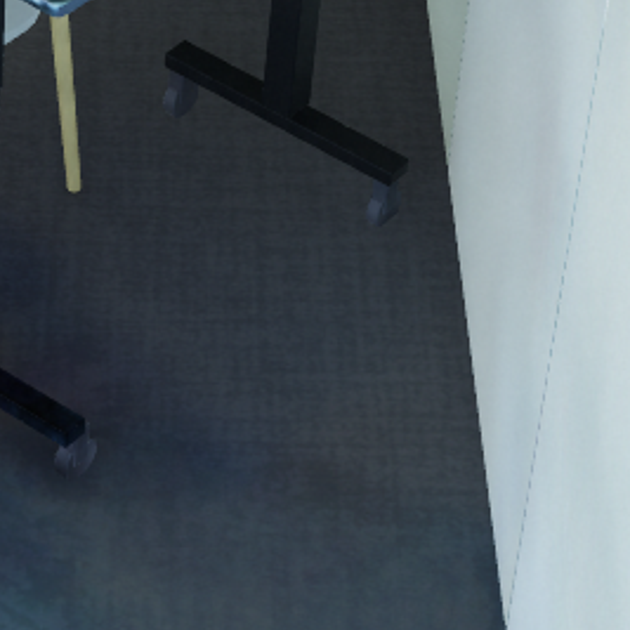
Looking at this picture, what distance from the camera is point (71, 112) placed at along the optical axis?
546.0 cm

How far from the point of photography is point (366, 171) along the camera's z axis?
5496 mm

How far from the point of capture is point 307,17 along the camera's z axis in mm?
5421

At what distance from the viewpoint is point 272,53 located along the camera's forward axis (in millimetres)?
5486
